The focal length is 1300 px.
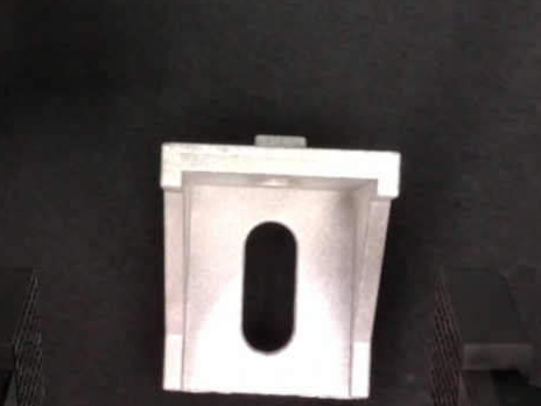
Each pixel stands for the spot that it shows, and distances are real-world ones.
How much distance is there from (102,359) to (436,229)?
0.207 feet

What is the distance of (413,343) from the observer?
0.230 m

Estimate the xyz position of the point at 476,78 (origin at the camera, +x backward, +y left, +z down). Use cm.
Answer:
(-23.1, -3.6, -2.2)

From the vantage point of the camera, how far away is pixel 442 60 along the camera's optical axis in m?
0.232

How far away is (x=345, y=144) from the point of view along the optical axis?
0.757 feet

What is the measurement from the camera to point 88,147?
230 mm

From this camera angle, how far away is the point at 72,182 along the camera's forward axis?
0.753ft

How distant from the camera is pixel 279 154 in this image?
189mm

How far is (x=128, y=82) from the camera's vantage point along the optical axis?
0.754 ft

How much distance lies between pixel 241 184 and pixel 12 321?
76mm

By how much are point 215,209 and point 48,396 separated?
0.144 ft

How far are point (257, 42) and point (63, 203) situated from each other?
45 mm

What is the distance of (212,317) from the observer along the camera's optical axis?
8.78 inches

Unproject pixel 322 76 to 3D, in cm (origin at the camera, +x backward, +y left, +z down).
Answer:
(-23.1, -0.9, -2.2)
